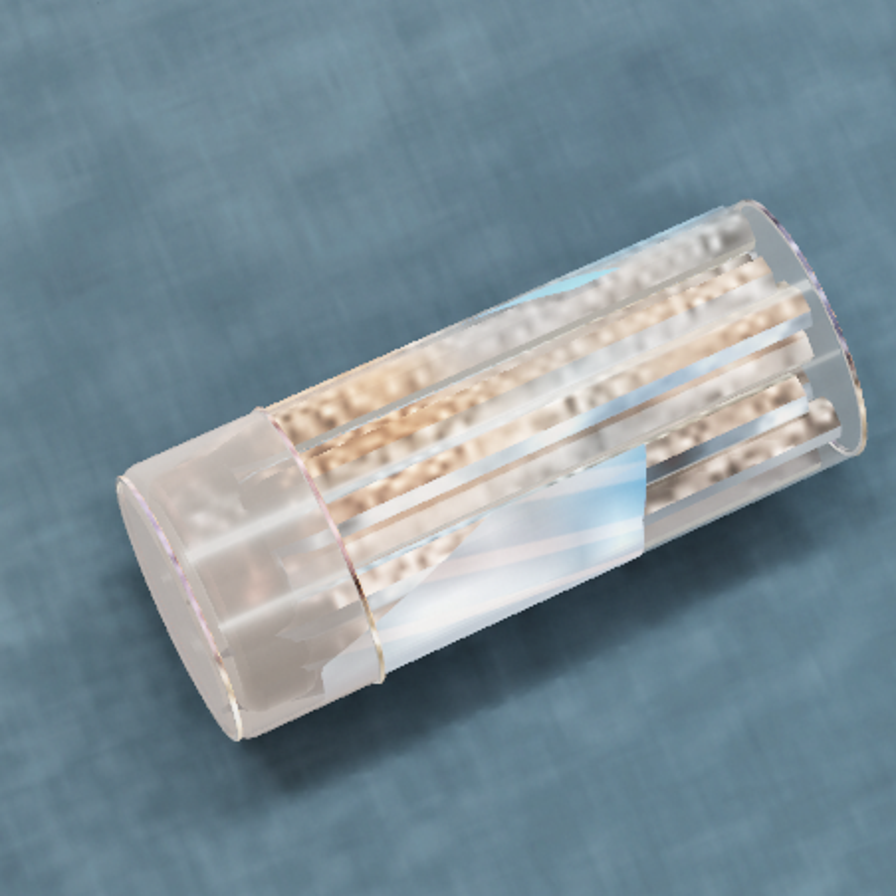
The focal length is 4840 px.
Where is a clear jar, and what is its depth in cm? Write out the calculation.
Pixel: (546, 488)
Edges: (335, 537), (834, 315)
Apparent size = √((834 - 335)² + (537 - 315)²) = 546 px
True size ≈ 9.0 cm
Distance from the camera = focal length × true size / apparent size = 4840 × 9.0 / 546 = 79.8 cm
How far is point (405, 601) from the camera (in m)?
0.778
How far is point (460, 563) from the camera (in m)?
0.780
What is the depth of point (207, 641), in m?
0.768
